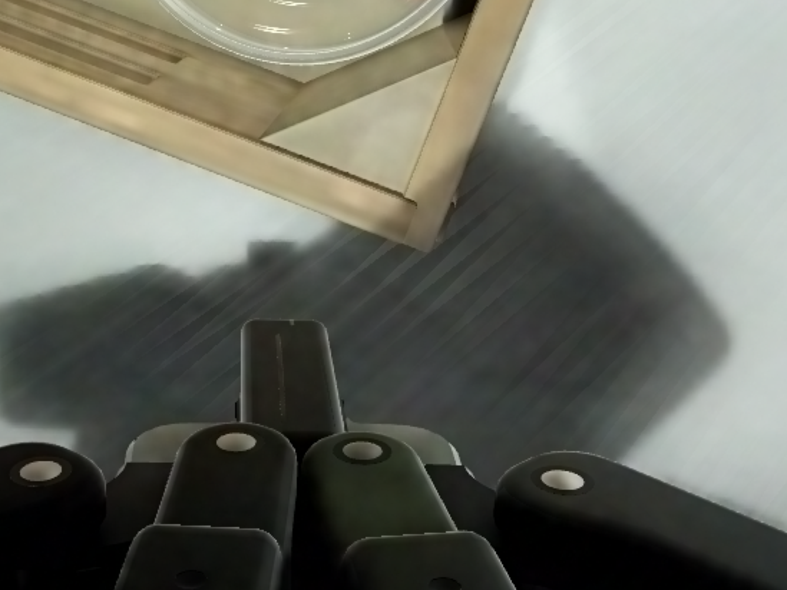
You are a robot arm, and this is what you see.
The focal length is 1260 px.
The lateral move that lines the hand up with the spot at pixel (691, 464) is 10.1 centimeters to the right.
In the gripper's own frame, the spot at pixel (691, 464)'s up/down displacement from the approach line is 6.9 centimeters down.
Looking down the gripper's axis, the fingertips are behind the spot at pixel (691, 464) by 11.4 centimeters.
